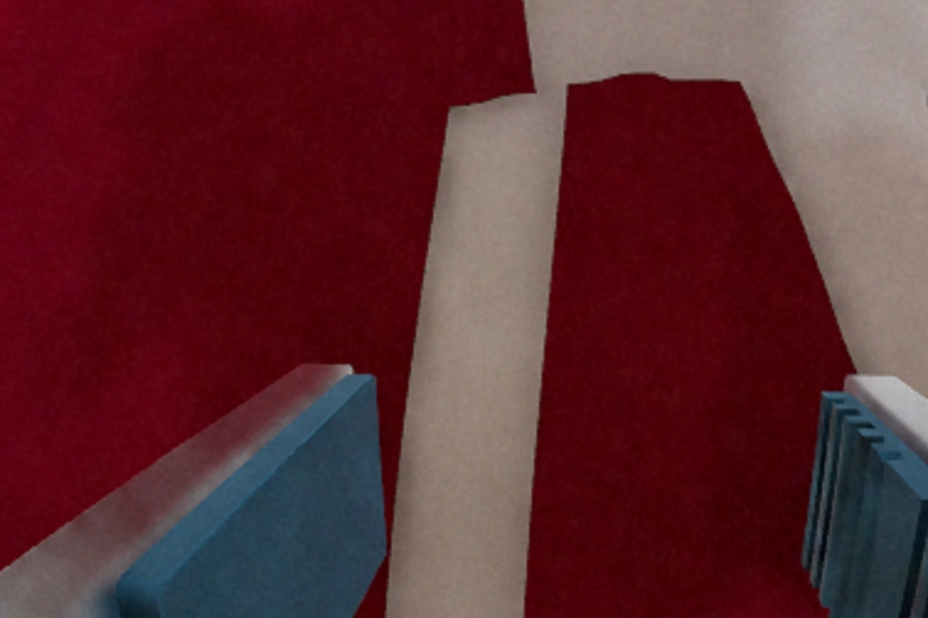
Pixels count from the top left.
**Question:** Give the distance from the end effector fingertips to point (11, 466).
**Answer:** 13.3 centimetres.

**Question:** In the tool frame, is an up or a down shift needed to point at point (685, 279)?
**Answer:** Up.

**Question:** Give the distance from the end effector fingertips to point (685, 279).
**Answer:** 6.9 centimetres.

